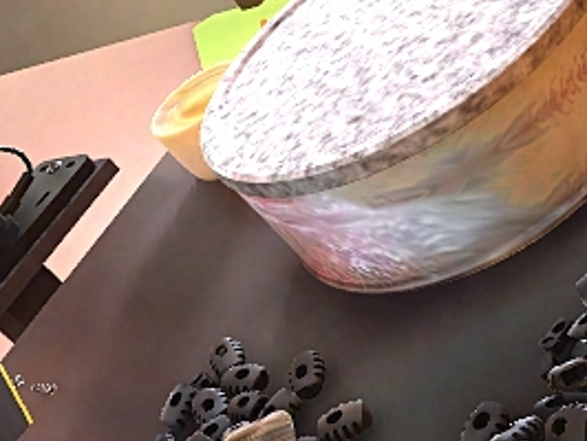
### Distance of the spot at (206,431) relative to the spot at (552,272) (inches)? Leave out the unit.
6.4

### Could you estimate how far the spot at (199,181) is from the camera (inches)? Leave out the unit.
26.2

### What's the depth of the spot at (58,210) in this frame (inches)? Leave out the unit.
29.5

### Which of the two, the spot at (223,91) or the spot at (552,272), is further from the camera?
spot at (223,91)

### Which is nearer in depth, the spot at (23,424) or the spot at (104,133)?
spot at (23,424)

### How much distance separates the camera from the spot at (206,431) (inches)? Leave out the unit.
17.8

